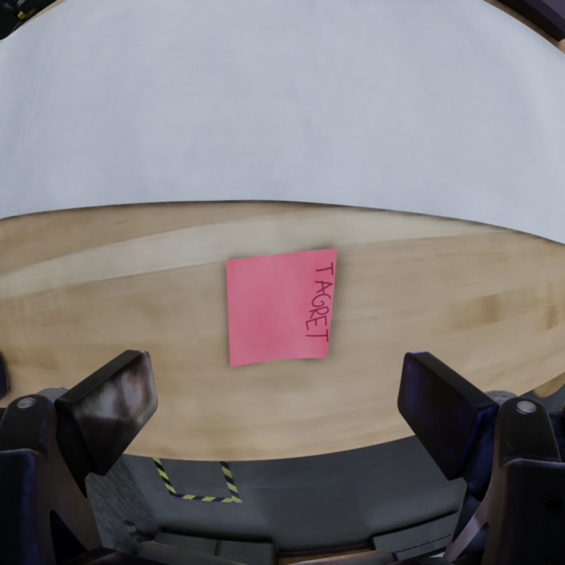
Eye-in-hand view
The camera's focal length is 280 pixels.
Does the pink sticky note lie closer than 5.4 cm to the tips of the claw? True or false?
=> false
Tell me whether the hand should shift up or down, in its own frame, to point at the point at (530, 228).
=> up
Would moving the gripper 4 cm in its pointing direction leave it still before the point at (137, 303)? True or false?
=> true
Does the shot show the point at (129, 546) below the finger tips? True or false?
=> true
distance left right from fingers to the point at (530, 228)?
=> right 22.8 cm
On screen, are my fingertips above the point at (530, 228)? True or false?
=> false
